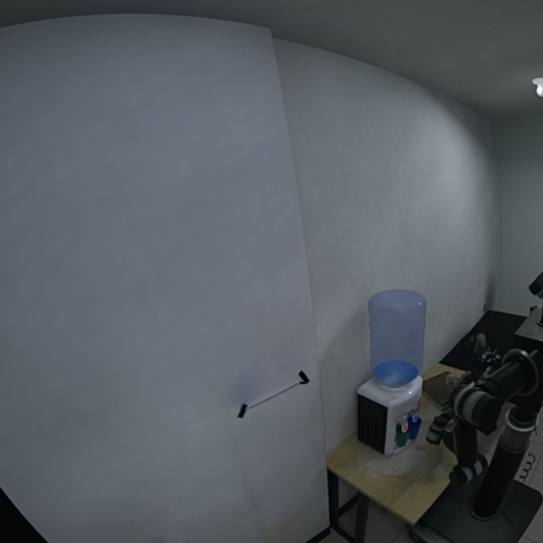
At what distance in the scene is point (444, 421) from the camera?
1038 millimetres

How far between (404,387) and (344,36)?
1577 mm

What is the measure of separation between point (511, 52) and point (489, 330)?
2034 millimetres

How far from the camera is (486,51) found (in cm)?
102.3

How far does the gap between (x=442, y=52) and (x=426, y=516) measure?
2.366m

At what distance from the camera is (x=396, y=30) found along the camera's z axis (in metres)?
0.948

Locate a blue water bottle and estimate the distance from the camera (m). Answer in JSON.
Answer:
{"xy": [403, 363], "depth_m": 1.231}

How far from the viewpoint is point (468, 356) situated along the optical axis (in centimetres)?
200.0

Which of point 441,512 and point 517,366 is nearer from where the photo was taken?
point 517,366

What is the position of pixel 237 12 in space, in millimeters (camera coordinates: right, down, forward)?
(-109, -862, 789)

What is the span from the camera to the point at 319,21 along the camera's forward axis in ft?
2.947

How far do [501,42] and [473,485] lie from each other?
230.7 centimetres

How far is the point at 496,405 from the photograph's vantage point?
2.154ft

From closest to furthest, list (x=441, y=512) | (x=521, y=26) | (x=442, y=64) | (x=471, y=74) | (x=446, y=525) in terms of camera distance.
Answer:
(x=521, y=26)
(x=446, y=525)
(x=441, y=512)
(x=442, y=64)
(x=471, y=74)

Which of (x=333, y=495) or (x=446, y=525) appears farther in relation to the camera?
(x=333, y=495)

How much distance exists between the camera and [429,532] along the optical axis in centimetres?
116.1

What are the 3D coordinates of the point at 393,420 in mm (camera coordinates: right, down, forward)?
(568, 688, 1269)

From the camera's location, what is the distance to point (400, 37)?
101.2cm
